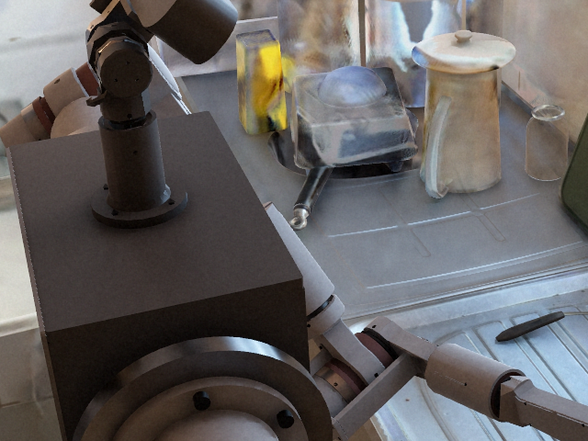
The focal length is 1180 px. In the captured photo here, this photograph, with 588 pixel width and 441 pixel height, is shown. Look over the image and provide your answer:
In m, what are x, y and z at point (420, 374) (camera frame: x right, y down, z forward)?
(0.133, 0.162, 1.240)

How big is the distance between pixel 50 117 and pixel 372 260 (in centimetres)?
67.9

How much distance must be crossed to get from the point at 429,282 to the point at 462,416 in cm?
30.2

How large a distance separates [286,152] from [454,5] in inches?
15.63

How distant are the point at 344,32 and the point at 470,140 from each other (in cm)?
44.5

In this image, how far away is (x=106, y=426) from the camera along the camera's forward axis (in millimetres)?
702

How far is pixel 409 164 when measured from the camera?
202.8cm

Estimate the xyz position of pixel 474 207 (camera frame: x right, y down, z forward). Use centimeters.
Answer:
(28.1, -2.1, 182.9)

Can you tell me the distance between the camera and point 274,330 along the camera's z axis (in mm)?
752

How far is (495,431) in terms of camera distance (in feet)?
4.483

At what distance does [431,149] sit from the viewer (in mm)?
1795

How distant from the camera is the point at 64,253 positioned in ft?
2.565

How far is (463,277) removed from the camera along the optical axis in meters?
1.659

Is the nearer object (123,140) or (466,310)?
(123,140)

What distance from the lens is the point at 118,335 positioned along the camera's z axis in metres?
0.720

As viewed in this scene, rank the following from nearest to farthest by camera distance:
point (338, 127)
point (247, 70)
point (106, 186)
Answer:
point (106, 186), point (338, 127), point (247, 70)

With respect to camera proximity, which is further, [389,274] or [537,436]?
[389,274]

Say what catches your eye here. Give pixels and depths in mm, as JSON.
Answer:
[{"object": "grey square container", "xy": [328, 131], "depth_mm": 1894}, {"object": "clear glass bottle", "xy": [542, 139], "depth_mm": 1840}, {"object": "bluish dome", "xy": [359, 90], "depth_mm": 1930}, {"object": "yellow rectangular container", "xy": [268, 95], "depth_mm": 2064}, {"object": "pot lid", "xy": [457, 45], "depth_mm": 1803}, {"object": "beige container", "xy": [446, 165], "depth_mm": 1853}]
